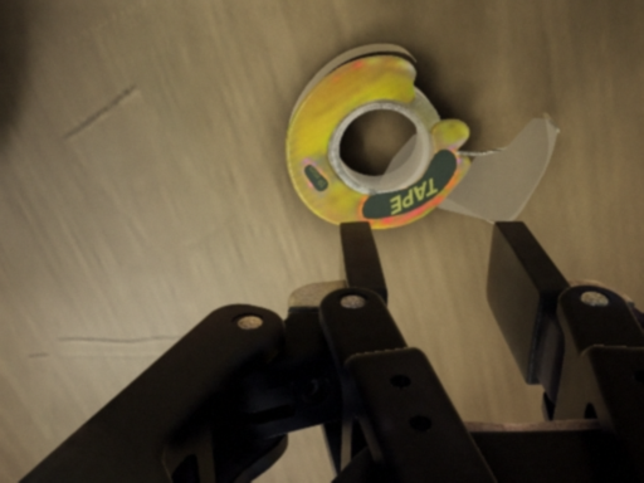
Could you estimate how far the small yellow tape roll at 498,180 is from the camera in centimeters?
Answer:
Around 21.1 cm.
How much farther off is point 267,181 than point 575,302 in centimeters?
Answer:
Around 10.1 cm.
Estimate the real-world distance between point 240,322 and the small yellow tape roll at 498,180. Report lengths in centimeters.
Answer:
Around 11.9 cm.
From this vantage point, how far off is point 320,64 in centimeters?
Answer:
Around 21.1 cm.
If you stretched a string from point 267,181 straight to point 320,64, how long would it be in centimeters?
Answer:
Around 4.1 cm.
